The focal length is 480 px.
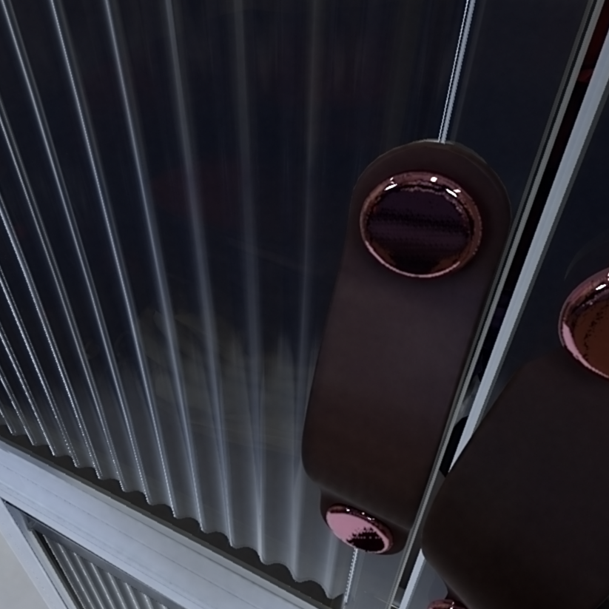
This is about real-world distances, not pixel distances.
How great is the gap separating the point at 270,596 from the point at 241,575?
1.1 centimetres

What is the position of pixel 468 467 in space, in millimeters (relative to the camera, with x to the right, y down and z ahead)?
(21, 21, 64)

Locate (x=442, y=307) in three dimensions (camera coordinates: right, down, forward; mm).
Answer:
(19, 0, 68)

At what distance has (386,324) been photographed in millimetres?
71

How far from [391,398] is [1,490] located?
9.69 inches

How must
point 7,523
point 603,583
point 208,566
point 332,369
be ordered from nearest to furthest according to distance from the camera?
point 603,583
point 332,369
point 208,566
point 7,523

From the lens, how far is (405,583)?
7.79 inches

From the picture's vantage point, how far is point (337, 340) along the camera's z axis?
0.073m

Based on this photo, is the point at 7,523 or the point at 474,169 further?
the point at 7,523

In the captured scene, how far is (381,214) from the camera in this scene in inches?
2.49

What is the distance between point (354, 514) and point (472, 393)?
122 millimetres

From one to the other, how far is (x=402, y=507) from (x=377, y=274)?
0.124ft

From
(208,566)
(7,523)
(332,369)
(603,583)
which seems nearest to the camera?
(603,583)

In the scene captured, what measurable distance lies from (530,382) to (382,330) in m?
0.020

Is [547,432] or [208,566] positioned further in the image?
[208,566]

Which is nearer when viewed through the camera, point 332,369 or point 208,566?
point 332,369

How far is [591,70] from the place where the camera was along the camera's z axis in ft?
0.617

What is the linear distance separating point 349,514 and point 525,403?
59 mm

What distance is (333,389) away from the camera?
7.5 cm

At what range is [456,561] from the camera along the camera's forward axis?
0.225 feet

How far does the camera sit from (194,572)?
0.580 ft

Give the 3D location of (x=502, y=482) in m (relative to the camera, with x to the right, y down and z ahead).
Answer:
(0.024, 0.022, 0.061)

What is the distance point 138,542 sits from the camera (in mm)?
185
